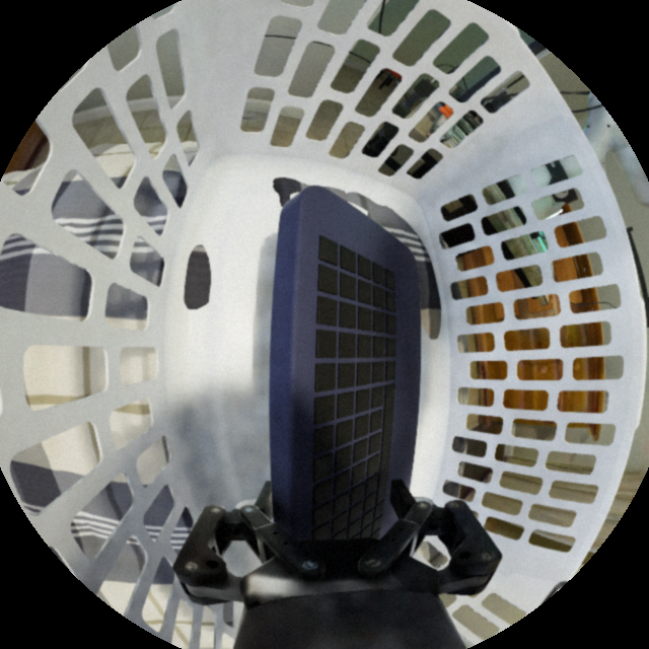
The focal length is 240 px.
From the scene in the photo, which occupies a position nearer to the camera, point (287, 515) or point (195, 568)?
point (195, 568)

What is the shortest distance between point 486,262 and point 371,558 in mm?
1666

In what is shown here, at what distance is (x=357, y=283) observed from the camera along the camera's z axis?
16.6 cm

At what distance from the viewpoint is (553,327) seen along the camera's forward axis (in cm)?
17.0

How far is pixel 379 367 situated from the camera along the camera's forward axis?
0.18 meters

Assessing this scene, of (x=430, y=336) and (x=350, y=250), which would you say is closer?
(x=350, y=250)

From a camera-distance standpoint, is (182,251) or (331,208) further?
(182,251)

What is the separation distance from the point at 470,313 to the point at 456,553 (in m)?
1.66

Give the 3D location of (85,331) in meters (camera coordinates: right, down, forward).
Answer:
(-0.103, 0.003, 0.070)

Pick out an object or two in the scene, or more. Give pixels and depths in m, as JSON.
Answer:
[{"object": "white laundry basket", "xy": [216, 387], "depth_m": 0.183}]

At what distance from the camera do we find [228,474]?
0.18 metres

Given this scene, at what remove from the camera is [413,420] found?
22.4 cm

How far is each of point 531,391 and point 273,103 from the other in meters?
1.62

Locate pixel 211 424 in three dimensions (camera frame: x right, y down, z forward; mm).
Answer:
(-96, 85, 180)

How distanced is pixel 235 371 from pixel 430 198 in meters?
0.30

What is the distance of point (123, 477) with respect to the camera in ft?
0.47

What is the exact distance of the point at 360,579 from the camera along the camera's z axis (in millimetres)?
59

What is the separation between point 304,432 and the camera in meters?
0.12
